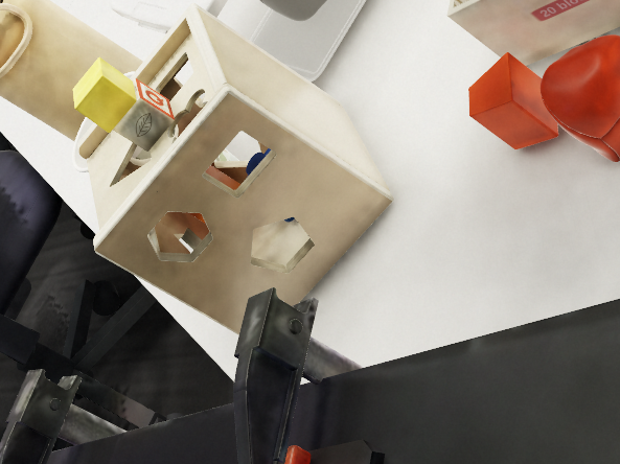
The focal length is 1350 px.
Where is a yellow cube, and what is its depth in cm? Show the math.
Location: (111, 95)
Edges: (87, 118), (121, 73)
Size in pixels = √((121 - 87)² + (118 - 73)²) = 56 px
Actual size ≈ 3.9 cm
Depth = focal length × actual size / size in pixels = 1350 × 3.9 / 56 = 94.0 cm
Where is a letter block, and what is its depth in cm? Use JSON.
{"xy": [143, 128], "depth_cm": 88.4}
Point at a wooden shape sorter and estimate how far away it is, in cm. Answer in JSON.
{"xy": [139, 233], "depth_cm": 85.5}
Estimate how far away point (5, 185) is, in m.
2.285
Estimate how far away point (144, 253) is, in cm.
86.2
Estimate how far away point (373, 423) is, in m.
0.535
